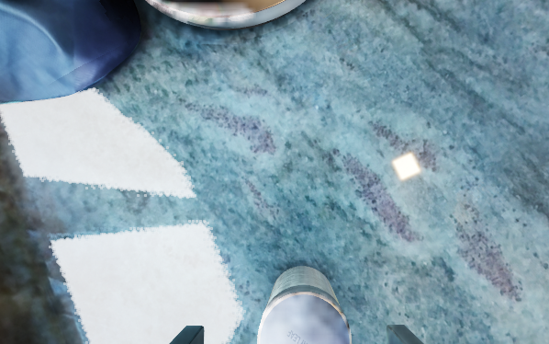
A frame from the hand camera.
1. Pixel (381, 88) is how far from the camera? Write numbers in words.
Twenty-five centimetres
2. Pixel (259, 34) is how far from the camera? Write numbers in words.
Twenty-seven centimetres
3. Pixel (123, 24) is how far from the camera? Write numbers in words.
Twenty-seven centimetres
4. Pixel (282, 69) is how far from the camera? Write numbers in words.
Twenty-six centimetres
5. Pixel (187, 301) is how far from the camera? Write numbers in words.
Twenty-four centimetres
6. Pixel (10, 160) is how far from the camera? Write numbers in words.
Twenty-seven centimetres
